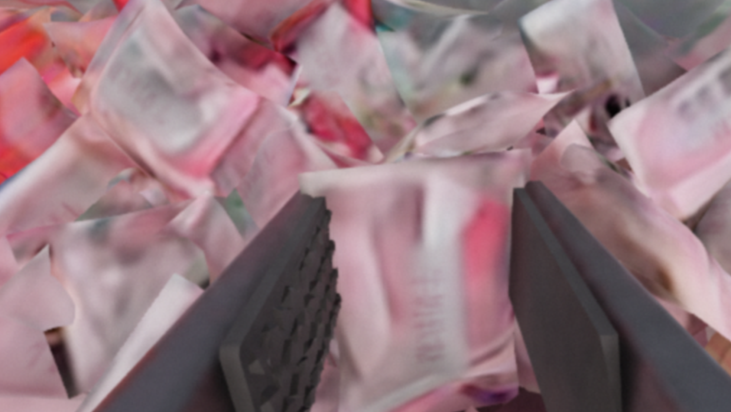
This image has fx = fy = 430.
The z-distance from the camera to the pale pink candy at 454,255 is 0.084 m.
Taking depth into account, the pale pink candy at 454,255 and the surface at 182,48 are 0.100 m apart.
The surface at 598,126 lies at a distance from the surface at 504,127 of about 0.040 m.
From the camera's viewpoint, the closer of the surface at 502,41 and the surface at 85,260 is the surface at 85,260.
